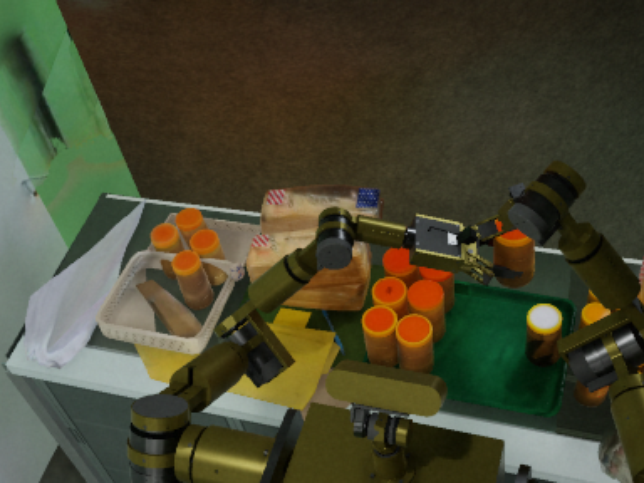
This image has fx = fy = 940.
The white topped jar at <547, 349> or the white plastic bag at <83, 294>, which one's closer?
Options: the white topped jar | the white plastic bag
the white topped jar
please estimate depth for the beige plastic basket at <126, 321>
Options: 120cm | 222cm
222cm
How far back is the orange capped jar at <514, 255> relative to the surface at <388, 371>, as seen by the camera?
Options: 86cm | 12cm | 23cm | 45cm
45cm
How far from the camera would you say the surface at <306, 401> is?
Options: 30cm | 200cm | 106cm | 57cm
200cm
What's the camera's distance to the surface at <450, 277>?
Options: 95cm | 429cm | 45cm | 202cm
202cm
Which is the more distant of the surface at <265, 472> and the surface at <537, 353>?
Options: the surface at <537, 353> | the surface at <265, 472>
the surface at <537, 353>
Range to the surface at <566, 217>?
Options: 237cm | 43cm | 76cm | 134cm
134cm
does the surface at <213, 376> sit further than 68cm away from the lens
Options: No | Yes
Yes
